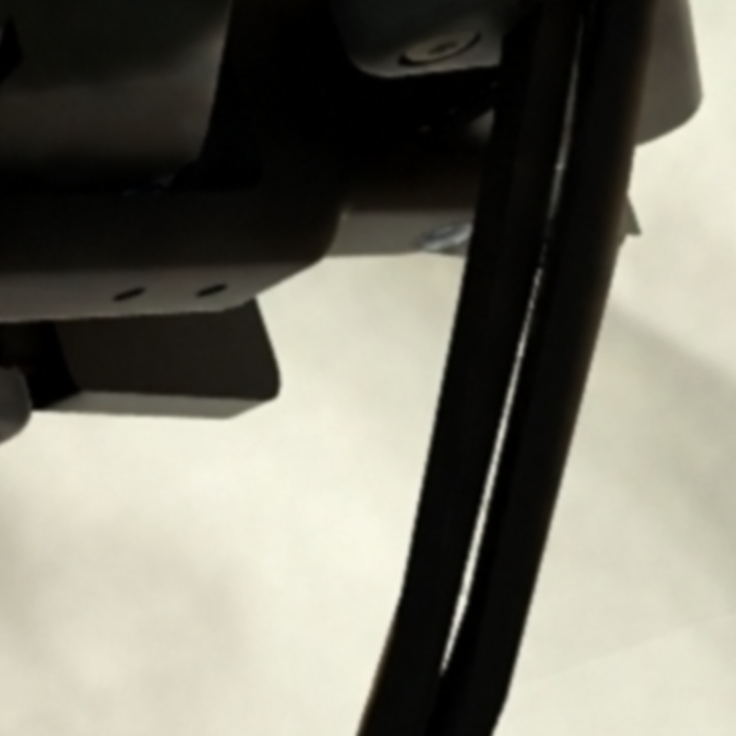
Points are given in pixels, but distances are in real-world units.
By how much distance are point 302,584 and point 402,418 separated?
0.03 meters

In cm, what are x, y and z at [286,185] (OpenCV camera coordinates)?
(-0.6, -1.3, 29.8)

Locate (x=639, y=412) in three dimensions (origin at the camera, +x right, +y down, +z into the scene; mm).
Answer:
(34, 6, 501)

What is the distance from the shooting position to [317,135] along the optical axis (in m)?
0.30

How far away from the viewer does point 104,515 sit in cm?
52.2

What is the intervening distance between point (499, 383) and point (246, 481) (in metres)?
0.24

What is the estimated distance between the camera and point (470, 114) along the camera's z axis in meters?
0.31

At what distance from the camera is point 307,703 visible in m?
0.52

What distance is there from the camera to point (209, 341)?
37.0 cm

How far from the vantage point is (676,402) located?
496mm

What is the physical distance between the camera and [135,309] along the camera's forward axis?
11.63 inches

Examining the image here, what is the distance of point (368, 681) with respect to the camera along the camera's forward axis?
0.52 metres

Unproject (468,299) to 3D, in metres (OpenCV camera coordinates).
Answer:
(0.007, -0.005, 0.281)

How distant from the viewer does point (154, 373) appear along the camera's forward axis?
1.176 ft
